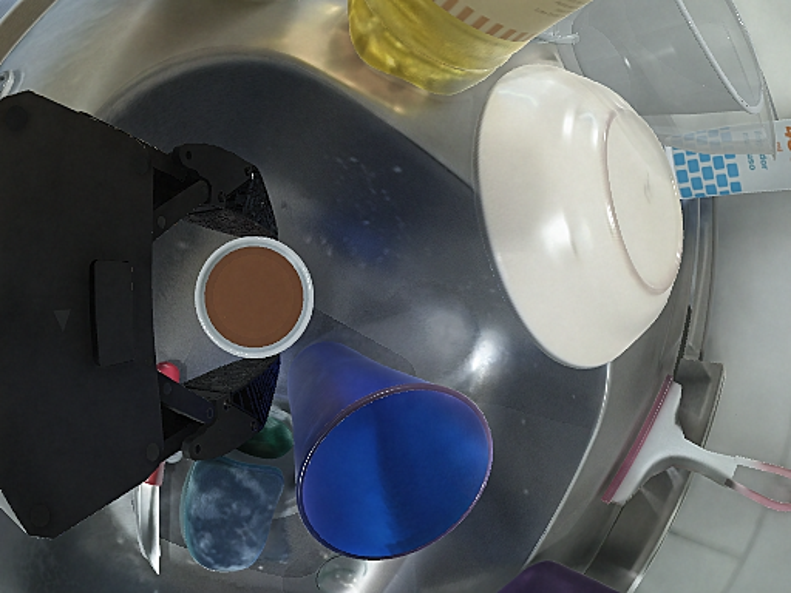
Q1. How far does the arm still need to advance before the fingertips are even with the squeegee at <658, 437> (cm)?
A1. 4.4 centimetres

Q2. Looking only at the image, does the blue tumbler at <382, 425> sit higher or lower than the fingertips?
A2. lower

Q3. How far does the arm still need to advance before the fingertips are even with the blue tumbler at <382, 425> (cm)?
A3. 2.1 centimetres

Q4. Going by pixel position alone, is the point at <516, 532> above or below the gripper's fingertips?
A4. below

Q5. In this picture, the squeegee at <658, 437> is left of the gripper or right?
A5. right

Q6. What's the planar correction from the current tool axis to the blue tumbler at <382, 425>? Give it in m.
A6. right by 0.060 metres, down by 0.083 metres

